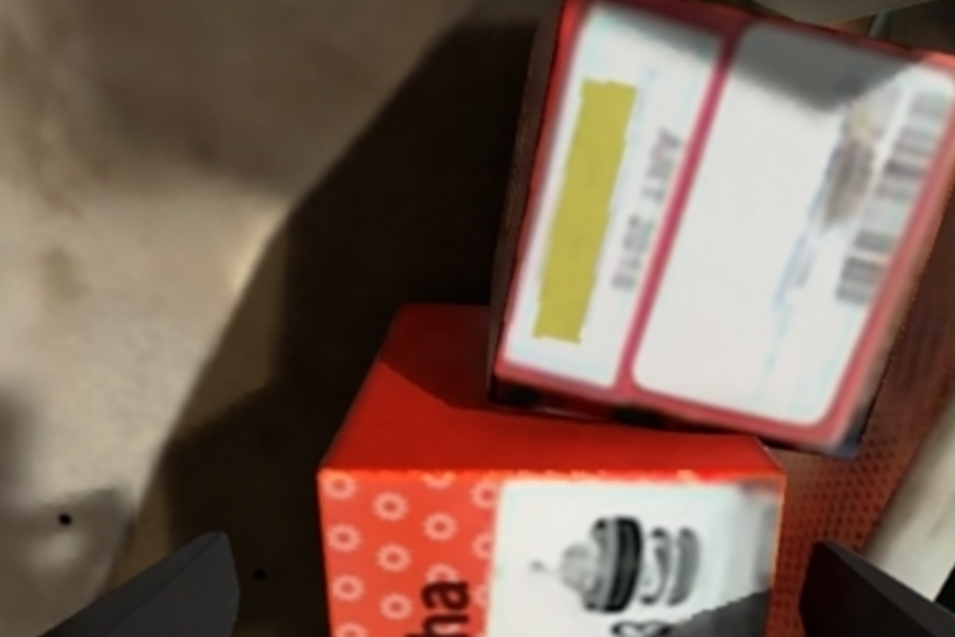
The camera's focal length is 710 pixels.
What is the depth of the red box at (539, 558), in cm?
9.5
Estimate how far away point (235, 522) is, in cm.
20.3
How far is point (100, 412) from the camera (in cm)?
19.4
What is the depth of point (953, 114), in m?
0.090
